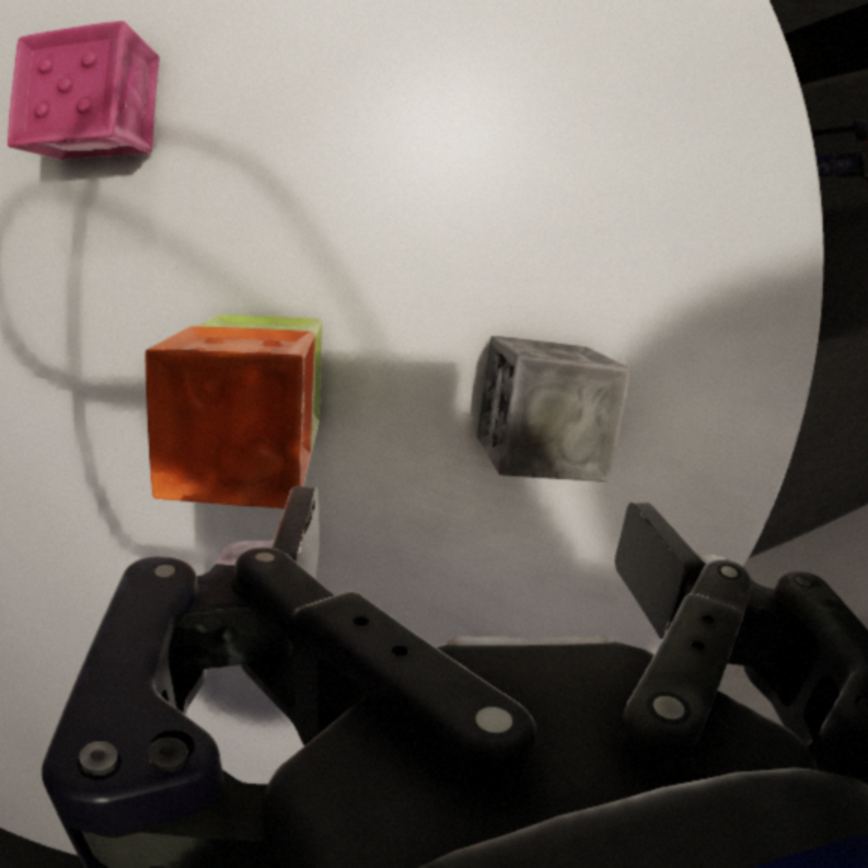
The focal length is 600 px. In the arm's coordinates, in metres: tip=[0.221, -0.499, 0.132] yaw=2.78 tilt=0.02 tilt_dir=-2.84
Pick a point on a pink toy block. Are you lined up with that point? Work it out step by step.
Pink toy block: at (55, 82)
Where the gripper would land: (424, 390)
Gap right in the picture: about -0.176 m
Gap up in the picture: about 0.144 m
Picture right, in the arm's axes = (cos(yaw), sin(yaw)) = (cos(2.78), sin(2.78)) = (-0.935, 0.354)
Picture up, in the arm's axes = (-sin(yaw), cos(yaw)) = (-0.354, -0.935)
Move = gap right * picture right + gap up * picture up = -0.176 * (-0.935, 0.354) + 0.144 * (-0.354, -0.935) = (0.114, -0.197) m
Target = tip + move = (0.221, -0.499) + (0.114, -0.197) = (0.335, -0.696) m
Distance to move = sqrt(0.114^2 + (-0.197)^2) = 0.228 m
Lined up (within 0.02 m)? 0.228 >= 0.02, so no
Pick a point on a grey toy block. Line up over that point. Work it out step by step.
Grey toy block: at (552, 412)
Where the gripper would land: (424, 390)
Gap right in the picture: about 0.049 m
Gap up in the picture: about 0.008 m, after correcting for the viewing angle (in raw pixels, the point is below the landing spot)
Picture right, in the arm's axes = (cos(yaw), sin(yaw)) = (cos(2.78), sin(2.78)) = (-0.935, 0.354)
Picture up, in the arm's axes = (-sin(yaw), cos(yaw)) = (-0.354, -0.935)
Move = gap right * picture right + gap up * picture up = 0.049 * (-0.935, 0.354) + 0.008 * (-0.354, -0.935) = (-0.049, 0.010) m
Target = tip + move = (0.221, -0.499) + (-0.049, 0.010) = (0.172, -0.489) m
Distance to move = sqrt((-0.049)^2 + 0.010^2) = 0.050 m
Lined up before the move (within 0.02 m)? 0.050 >= 0.02, so no
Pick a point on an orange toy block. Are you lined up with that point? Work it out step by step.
Orange toy block: at (220, 419)
Where the gripper would land: (424, 390)
Gap right in the picture: about -0.079 m
Gap up in the picture: about 0.012 m, after correcting for the viewing angle (in raw pixels, the point is below the landing spot)
Picture right, in the arm's axes = (cos(yaw), sin(yaw)) = (cos(2.78), sin(2.78)) = (-0.935, 0.354)
Picture up, in the arm's axes = (-sin(yaw), cos(yaw)) = (-0.354, -0.935)
Move = gap right * picture right + gap up * picture up = -0.079 * (-0.935, 0.354) + 0.012 * (-0.354, -0.935) = (0.070, -0.039) m
Target = tip + move = (0.221, -0.499) + (0.070, -0.039) = (0.291, -0.538) m
Distance to move = sqrt(0.070^2 + (-0.039)^2) = 0.080 m
Lined up (within 0.02 m)? 0.080 >= 0.02, so no
